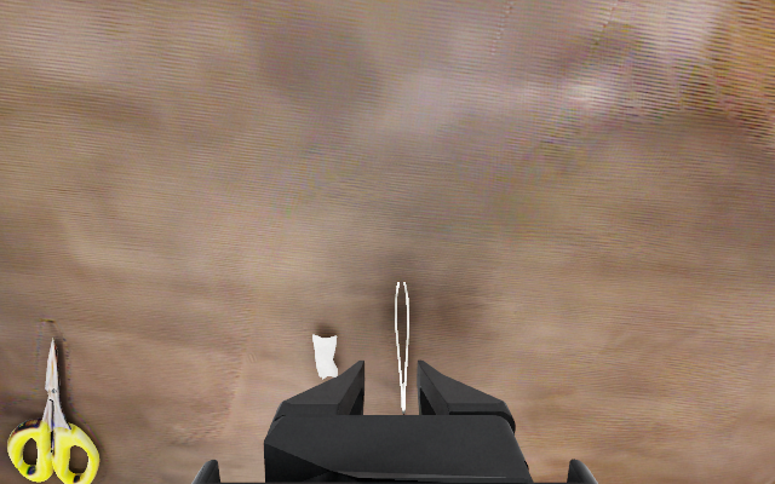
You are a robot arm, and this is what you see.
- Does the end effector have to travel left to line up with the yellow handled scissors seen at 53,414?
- yes
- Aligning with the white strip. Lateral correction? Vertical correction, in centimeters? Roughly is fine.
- 4 centimeters left and 0 centimeters up
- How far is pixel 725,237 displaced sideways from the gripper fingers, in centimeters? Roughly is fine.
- 18 centimeters right
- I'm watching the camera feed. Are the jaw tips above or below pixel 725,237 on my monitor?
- below
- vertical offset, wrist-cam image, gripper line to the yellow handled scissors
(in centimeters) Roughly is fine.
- 4 centimeters down
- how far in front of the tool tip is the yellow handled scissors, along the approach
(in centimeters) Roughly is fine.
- 2 centimeters
